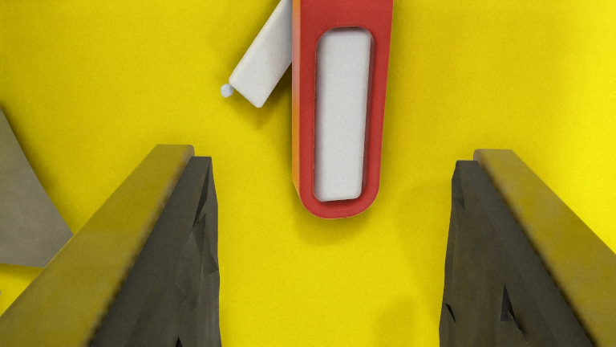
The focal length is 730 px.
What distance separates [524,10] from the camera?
10.4 centimetres

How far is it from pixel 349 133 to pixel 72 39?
43mm

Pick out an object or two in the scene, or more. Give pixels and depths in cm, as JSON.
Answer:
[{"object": "foam strip", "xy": [272, 42], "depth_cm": 10.1}, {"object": "small red cutter", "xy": [324, 57], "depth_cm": 9.5}]

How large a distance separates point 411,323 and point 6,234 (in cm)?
6.5

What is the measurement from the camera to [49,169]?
0.372 feet

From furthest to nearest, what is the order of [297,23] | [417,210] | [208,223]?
[417,210], [297,23], [208,223]

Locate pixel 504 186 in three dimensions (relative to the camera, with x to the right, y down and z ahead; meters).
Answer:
(0.017, 0.001, 0.065)

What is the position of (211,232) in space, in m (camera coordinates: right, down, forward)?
(-0.010, 0.006, 0.073)

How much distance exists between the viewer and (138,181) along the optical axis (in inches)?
2.55

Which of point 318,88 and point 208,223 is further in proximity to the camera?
point 318,88

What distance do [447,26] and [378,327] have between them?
1.97 inches

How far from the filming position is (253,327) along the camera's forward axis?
0.122 metres

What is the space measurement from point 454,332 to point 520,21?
52 millimetres

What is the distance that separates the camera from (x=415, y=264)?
118 mm

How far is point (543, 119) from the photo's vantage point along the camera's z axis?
10.9 cm

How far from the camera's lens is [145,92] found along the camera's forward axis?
109 millimetres

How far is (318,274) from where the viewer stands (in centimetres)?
11.9

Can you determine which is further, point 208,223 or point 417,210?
point 417,210
